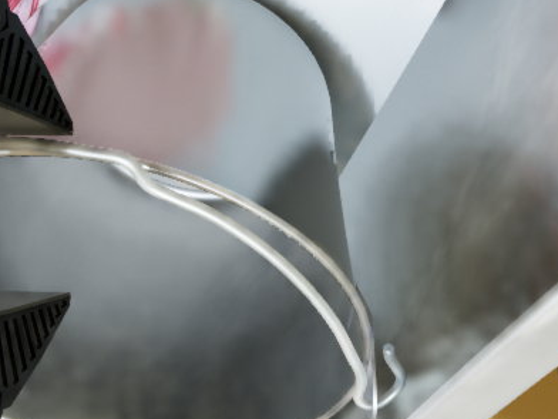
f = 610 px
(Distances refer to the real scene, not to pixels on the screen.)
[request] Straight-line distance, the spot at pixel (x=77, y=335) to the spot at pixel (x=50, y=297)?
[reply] About 0.211m
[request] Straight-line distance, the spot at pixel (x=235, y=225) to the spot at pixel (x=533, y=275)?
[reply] About 0.097m
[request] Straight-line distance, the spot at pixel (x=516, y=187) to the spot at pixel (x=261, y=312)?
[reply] About 0.213m
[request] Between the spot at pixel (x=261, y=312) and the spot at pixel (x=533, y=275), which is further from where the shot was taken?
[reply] The spot at pixel (x=261, y=312)
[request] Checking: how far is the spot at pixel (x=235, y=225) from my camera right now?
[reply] About 0.204m
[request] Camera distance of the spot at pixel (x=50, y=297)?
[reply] About 0.186m
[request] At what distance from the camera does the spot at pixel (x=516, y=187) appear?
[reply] About 0.217m
